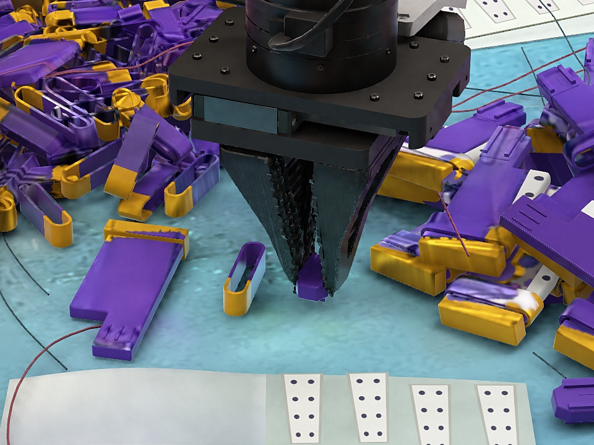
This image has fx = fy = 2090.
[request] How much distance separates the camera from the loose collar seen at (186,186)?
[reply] 36.1 inches.
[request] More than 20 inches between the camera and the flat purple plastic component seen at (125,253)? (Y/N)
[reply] Y
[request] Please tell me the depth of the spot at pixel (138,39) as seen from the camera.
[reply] 38.3 inches or so.
